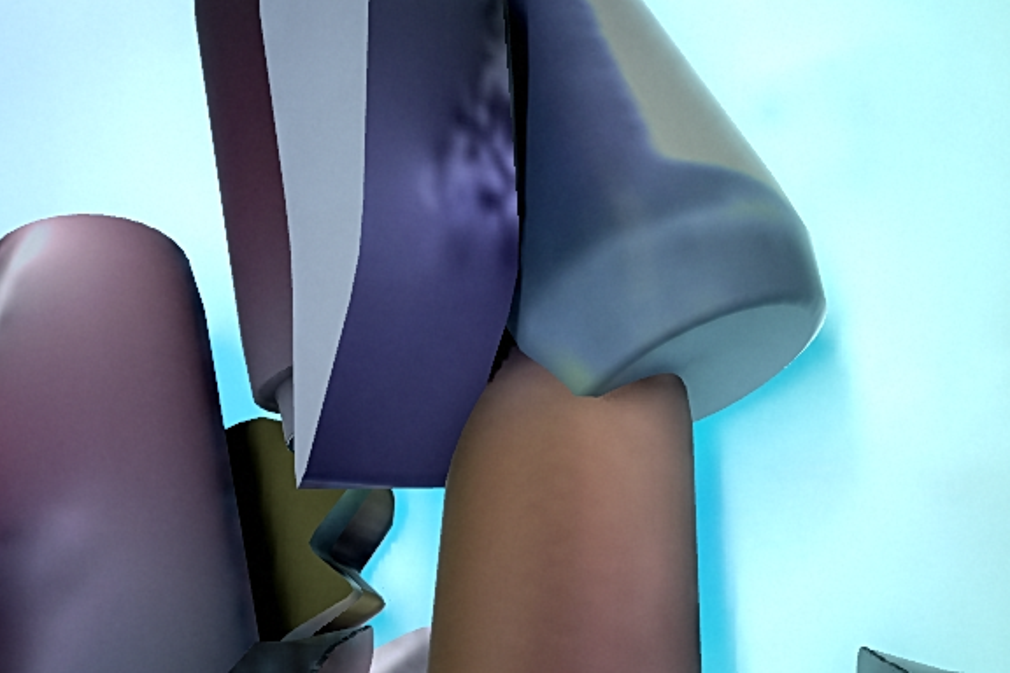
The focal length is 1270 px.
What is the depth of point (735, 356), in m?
0.240
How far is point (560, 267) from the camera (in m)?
0.220
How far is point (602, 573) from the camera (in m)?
0.209
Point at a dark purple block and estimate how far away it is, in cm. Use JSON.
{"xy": [377, 104], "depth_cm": 21.1}
